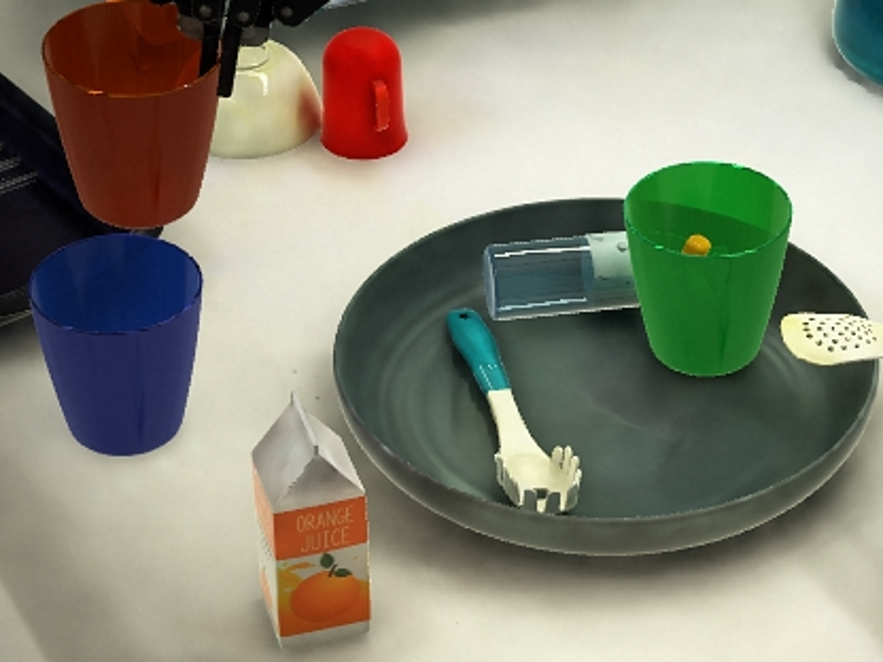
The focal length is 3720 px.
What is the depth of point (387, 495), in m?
1.676
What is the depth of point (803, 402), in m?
1.728
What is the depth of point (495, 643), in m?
1.596
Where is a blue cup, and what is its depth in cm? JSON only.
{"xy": [98, 334], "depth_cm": 163.5}
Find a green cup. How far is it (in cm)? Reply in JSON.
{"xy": [737, 215], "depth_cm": 175.3}
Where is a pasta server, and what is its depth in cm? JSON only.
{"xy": [514, 463], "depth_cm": 167.8}
